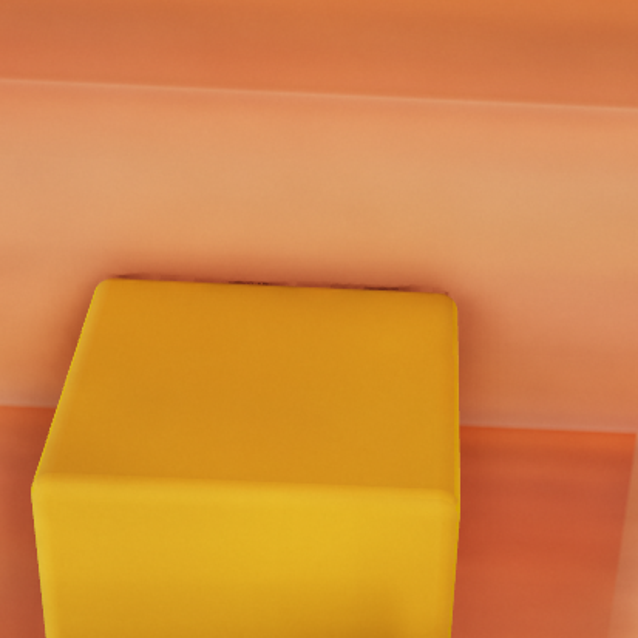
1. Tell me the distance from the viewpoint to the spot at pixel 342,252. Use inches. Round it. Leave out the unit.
6
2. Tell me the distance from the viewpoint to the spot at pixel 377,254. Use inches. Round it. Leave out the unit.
6
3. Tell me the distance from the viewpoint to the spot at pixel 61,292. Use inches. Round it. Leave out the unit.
6
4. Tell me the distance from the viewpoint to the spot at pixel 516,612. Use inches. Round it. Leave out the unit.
6
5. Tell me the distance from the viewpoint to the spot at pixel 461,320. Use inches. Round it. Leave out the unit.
6
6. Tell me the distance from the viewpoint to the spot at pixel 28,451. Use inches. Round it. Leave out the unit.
6
